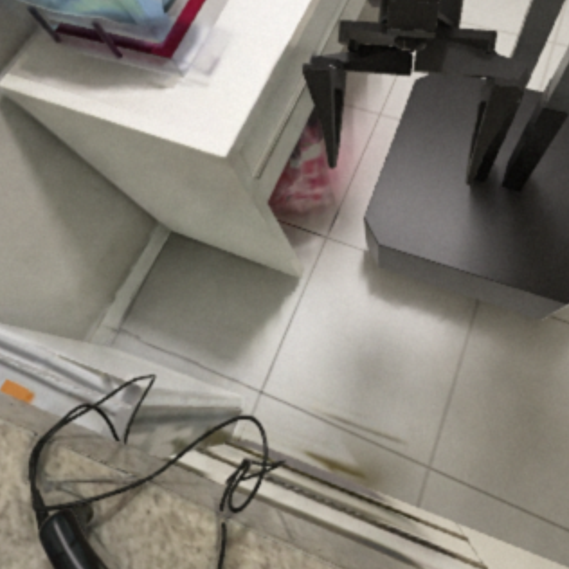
At what distance from the camera does the scanner cable at column 33, row 472 appear, in cm?
Somewhere near 48.6 centimetres.

is the drawer at column 409, row 528 closer than 43 centimetres to the camera
(yes/no)
no

Seen from the camera, which is farther off, point column 198, row 510 or point column 22, row 40?
Farther: point column 22, row 40

Which one is deeper in the image, point column 80, row 379 or point column 330, row 521?
Point column 80, row 379, it's more distant.

How far is point column 366, row 267 from me, looking through this camera, in cm?
That's 143.2 centimetres.

Determine whether point column 398, row 294 is located at a distance greater than 300 centimetres from the camera. (yes/no)
no

Check: point column 514, row 334 nearer than 200 centimetres to camera? (yes/no)
yes

